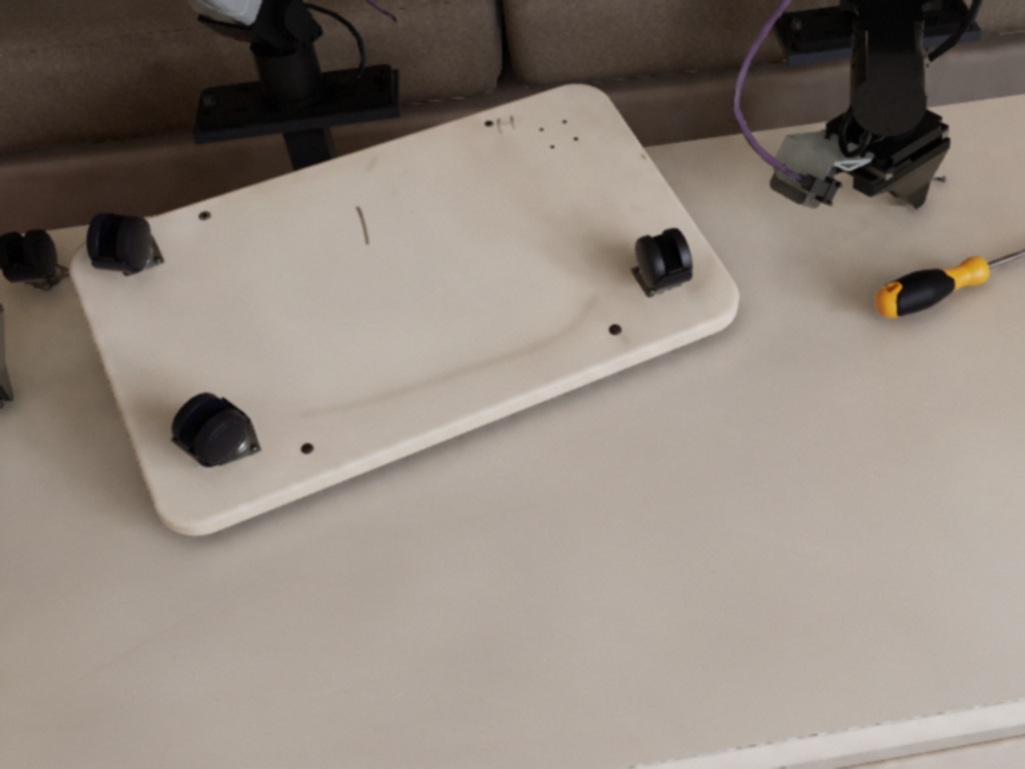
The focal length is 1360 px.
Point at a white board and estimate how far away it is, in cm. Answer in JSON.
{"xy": [405, 326], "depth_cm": 108.5}
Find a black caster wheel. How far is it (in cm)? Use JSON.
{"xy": [24, 259], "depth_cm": 119.0}
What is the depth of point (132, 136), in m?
1.650
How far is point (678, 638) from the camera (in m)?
0.910
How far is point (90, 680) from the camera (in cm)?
91.2
